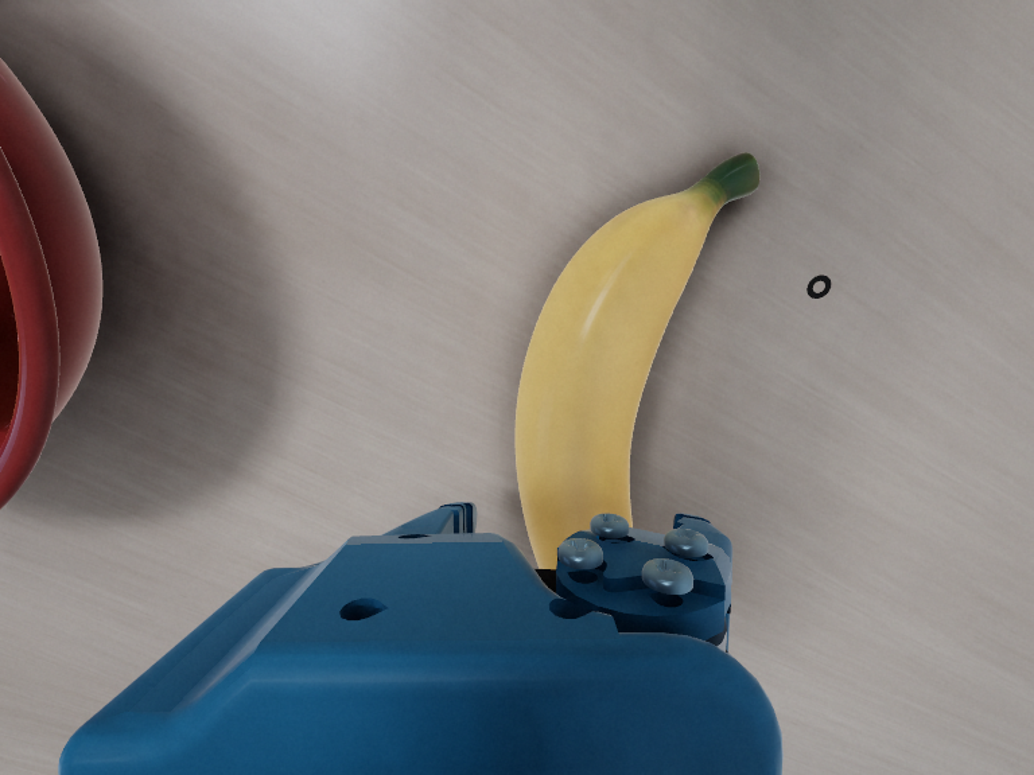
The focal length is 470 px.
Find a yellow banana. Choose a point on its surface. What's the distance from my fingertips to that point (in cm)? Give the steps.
Where the fingertips would meet: pixel (511, 503), depth ≈ 13.9 cm
Yellow banana: pixel (571, 408), depth ≈ 11.8 cm
Ahead = object depth − fingertip depth = 11.8 − 13.9 = -2.1 cm
Right of the fingertips ≈ 1.5 cm
Down from the fingertips ≈ -2.9 cm
Total distance = √(ahead² + right² + down²) = √((-2.1)² + 1.5² + (-2.9)²) = 3.9 cm
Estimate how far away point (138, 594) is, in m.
0.19
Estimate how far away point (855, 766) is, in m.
0.23
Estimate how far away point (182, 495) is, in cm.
17.2
